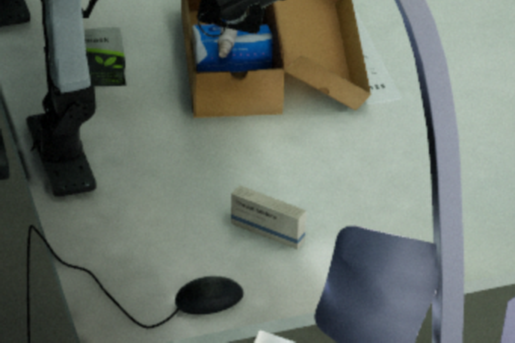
Camera distance of the brown cardboard box?
14.8ft from the camera.

would the black computer mouse seen at x=200, y=296 be more than 0.09ft across
yes

longest dimension the black computer mouse seen at x=200, y=296
It comes to about 0.3ft.

Looking at this picture, how long is the white medicine carton?
Roughly 0.4ft.

Quick one: depth of the white medicine carton?
Estimated at 13.6ft.

